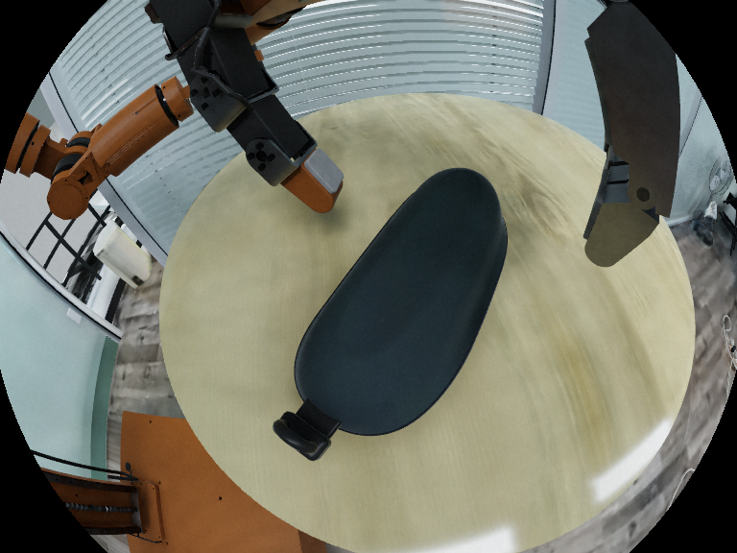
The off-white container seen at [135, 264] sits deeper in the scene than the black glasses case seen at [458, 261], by 105cm.
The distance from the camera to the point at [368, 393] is 8cm.
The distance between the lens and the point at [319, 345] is 9cm.
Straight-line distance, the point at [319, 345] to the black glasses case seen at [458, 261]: 6cm.
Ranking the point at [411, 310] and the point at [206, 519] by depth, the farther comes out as the point at [206, 519].
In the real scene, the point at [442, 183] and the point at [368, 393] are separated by 11cm, point to point.
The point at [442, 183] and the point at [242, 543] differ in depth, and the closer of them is the point at [442, 183].
